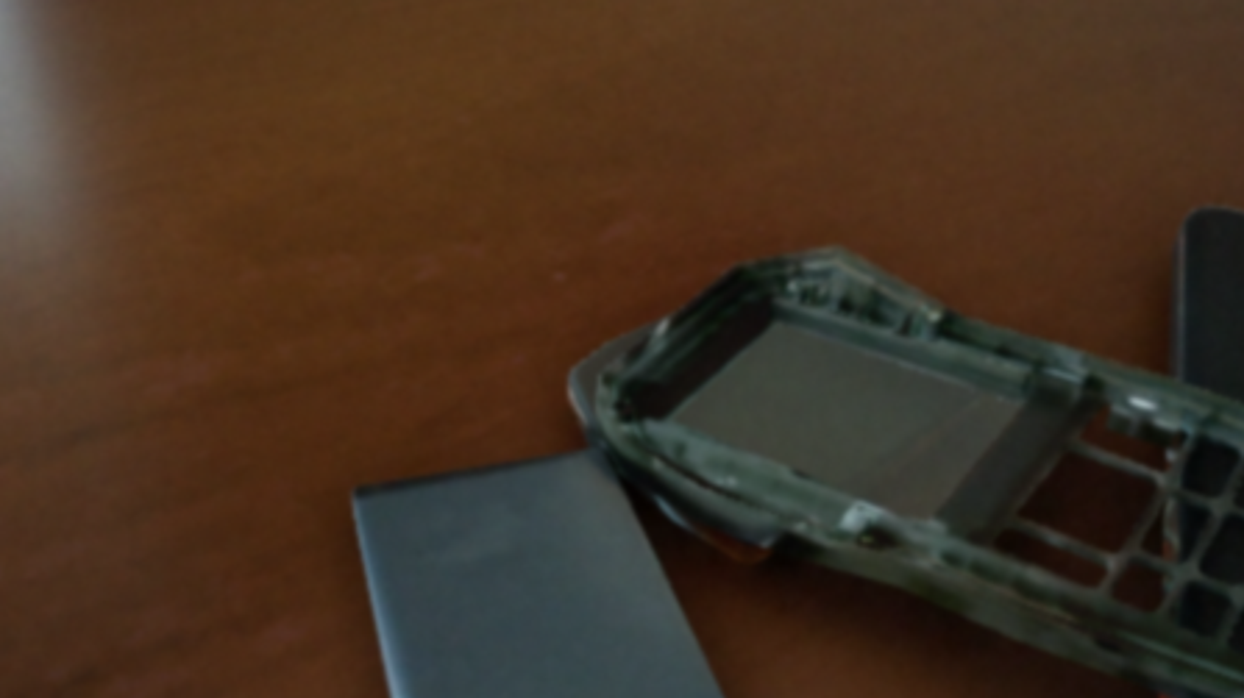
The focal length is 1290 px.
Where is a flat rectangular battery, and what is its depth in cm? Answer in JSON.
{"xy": [577, 627], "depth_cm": 17.7}
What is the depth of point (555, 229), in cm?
26.8
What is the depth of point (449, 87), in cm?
31.4
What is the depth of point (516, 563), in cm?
18.5
